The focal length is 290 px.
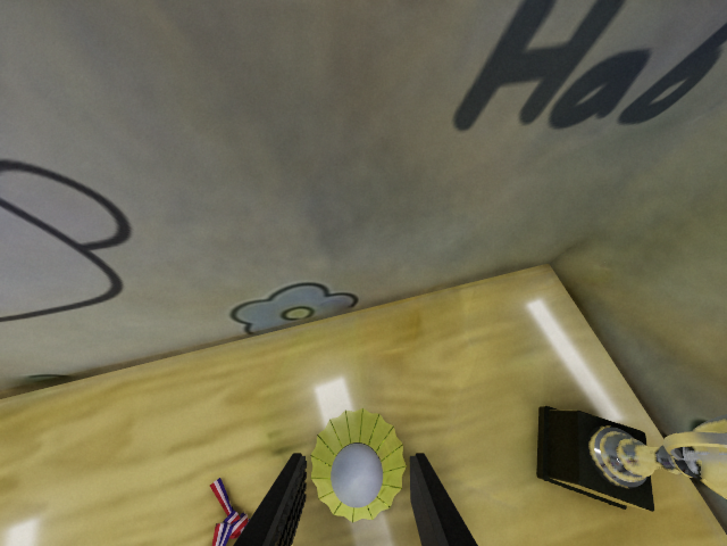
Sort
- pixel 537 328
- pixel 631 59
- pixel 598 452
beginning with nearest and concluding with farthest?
pixel 631 59
pixel 598 452
pixel 537 328

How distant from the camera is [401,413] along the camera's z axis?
216mm

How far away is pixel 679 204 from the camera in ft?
0.538

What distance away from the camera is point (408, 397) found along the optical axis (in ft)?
0.724

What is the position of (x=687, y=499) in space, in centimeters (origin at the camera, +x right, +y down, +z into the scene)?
(21.6, 15.1, 19.2)

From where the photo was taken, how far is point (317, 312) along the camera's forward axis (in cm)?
24.1

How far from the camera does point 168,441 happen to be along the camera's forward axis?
0.206 m

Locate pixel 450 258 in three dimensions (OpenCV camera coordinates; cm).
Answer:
(6.6, -1.1, 22.1)

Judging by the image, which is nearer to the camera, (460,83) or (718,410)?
(460,83)

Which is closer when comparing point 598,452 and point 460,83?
point 460,83

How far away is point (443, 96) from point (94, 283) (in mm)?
179

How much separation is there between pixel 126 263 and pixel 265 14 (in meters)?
0.126

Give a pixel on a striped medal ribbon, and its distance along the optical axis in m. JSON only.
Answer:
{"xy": [241, 523], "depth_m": 0.177}

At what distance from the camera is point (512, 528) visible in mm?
185

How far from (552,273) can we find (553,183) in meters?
0.149

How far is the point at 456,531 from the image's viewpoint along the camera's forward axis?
90 mm

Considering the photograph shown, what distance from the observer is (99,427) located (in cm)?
21.0

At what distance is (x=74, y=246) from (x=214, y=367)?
138mm
